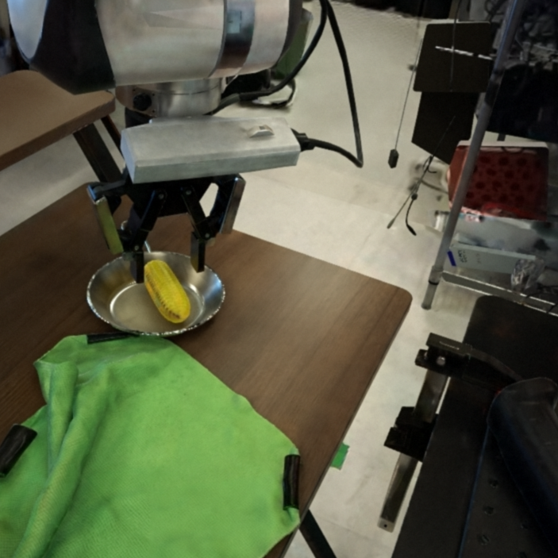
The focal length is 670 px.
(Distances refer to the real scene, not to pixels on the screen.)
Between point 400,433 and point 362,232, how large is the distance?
5.325 feet

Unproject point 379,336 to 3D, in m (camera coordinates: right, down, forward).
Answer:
(0.103, 0.059, 0.697)

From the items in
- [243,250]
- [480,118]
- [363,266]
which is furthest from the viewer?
[363,266]

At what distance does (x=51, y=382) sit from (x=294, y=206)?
182.0 centimetres

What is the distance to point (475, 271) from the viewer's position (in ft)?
6.921

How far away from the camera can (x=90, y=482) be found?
1.690ft

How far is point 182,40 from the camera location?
400 mm

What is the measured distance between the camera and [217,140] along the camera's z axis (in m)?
0.504

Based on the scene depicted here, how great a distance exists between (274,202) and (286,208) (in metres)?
0.053

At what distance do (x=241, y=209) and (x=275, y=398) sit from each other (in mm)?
1695

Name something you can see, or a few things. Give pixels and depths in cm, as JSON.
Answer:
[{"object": "yellow corn toy", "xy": [165, 296], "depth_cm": 66.1}]

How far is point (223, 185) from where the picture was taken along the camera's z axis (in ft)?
2.033

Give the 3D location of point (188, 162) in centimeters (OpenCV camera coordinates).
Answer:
(-6.6, -8.5, 48.8)

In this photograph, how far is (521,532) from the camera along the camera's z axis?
461 millimetres

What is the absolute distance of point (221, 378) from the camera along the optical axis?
0.623 m

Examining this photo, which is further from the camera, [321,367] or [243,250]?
[243,250]

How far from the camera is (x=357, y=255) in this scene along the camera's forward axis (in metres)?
2.113

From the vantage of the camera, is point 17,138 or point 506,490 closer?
point 506,490
